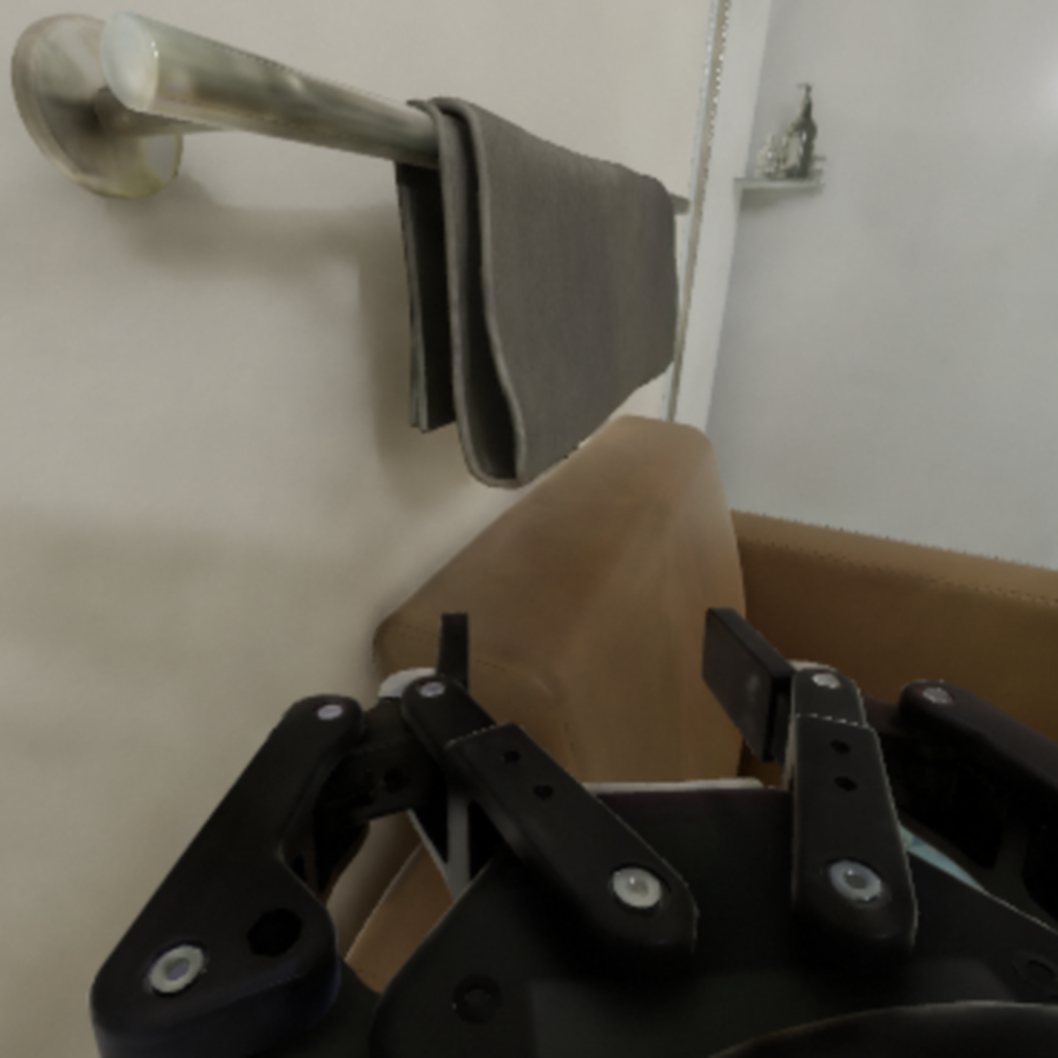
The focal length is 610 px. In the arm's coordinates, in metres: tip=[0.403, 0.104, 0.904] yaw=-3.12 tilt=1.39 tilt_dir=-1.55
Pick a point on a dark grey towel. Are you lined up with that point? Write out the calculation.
Dark grey towel: at (497, 299)
Spot straight below the gripper: below the image
Error right in the image: about -0.019 m
Error up in the image: about 0.128 m
Image right, in the arm's axes = (cos(yaw), sin(yaw)) = (cos(-3.12), sin(-3.12)) = (-1.000, -0.022)
Image up, in the arm's axes = (-sin(yaw), cos(yaw)) = (0.022, -1.000)
Move = error right * image right + error up * image up = -0.019 * (-1.000, -0.022) + 0.128 * (0.022, -1.000) = (0.022, -0.128) m
New position = tip + move = (0.403, 0.104) + (0.022, -0.128) = (0.425, -0.024) m
Distance to move = sqrt(0.022^2 + (-0.128)^2) = 0.130 m
Lined up (within 0.02 m)? 0.130 >= 0.02, so no
